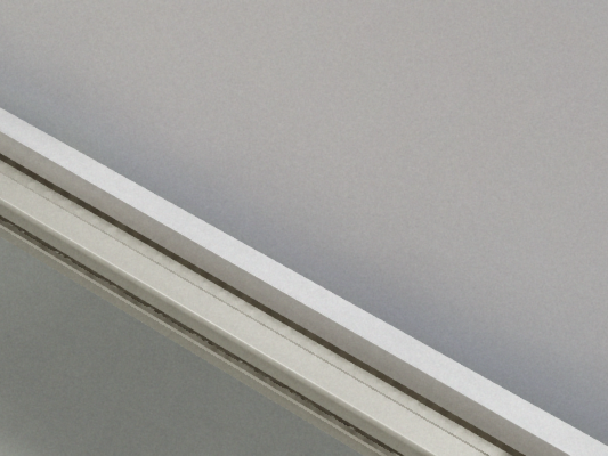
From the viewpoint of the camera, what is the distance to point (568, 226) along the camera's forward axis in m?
0.19

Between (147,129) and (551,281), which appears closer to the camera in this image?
(551,281)

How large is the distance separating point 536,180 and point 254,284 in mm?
116

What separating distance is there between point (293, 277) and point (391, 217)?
0.191 ft

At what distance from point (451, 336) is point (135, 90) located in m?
0.12

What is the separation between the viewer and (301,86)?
0.682 ft

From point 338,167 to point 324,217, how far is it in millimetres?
24

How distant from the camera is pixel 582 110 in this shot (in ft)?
0.55

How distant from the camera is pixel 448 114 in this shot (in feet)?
0.62

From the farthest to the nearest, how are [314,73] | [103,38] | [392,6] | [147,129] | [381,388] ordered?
[381,388] > [147,129] > [103,38] > [314,73] > [392,6]

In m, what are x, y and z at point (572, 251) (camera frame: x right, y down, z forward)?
(0.064, 0.006, 0.199)

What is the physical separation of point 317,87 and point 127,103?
0.08 metres

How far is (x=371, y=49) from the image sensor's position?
0.19m

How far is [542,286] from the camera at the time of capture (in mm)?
214

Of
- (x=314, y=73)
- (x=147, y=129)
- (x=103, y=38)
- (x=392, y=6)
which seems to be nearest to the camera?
(x=392, y=6)

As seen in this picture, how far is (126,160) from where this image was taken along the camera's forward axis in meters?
0.28

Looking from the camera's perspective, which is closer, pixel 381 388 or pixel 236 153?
pixel 236 153

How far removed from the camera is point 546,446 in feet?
0.83

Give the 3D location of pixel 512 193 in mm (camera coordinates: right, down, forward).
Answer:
(49, -8, 195)

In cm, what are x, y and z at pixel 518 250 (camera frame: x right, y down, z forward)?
(5.4, 0.6, 20.9)

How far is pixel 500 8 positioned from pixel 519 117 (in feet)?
0.09

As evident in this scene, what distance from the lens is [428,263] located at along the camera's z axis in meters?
0.23

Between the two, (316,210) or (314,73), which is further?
(316,210)
